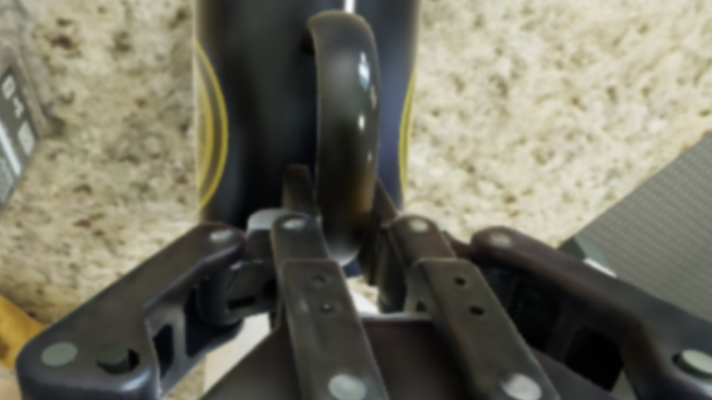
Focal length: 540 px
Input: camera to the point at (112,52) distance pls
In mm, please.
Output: 246 millimeters
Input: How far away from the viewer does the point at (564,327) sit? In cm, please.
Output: 12.5 centimeters
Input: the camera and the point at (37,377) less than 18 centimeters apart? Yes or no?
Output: yes
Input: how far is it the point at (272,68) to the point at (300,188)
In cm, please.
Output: 4.2 centimeters
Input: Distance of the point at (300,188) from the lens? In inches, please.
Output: 6.0 inches
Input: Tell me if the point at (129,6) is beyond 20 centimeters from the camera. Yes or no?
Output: yes
